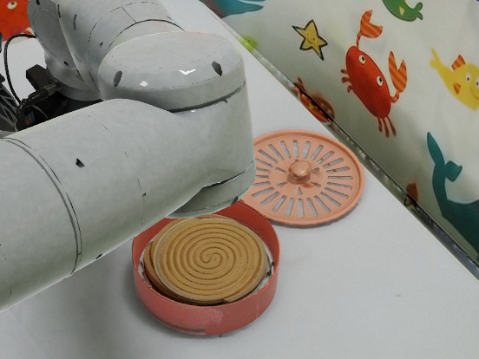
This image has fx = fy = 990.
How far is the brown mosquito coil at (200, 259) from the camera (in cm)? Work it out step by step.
True size ~ 12.0 cm
Opposite edges: (153, 257), (267, 264)
Apparent size = sqrt((267 - 153)**2 + (264 - 257)**2) = 114 px
Depth = focal length * true size / apparent size = 990 * 12.0 / 114 = 104.2 cm
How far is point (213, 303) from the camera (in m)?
1.027
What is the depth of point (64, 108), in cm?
103.7
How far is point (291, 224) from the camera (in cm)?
115.0
